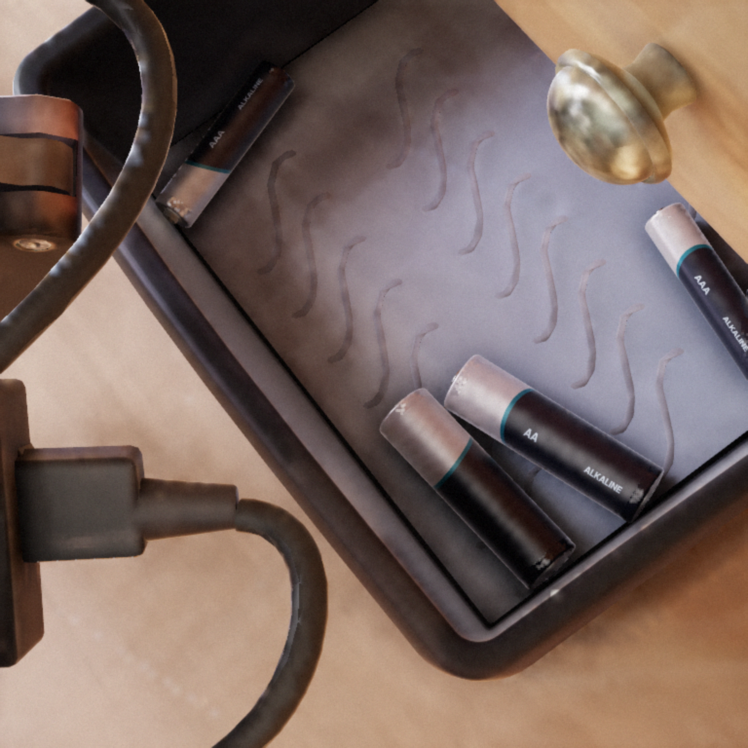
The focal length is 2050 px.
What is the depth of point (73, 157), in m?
0.36
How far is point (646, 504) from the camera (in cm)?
45.6
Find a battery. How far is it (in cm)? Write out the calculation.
Position in the image: (520, 523)
Edges: (397, 403), (556, 571)
Size in pixels = sqrt((556 - 397)^2 + (571 - 403)^2) = 231 px
True size: about 5.1 cm
Depth = focal length * true size / size in pixels = 2050 * 5.1 / 231 = 45.3 cm
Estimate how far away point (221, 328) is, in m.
0.43
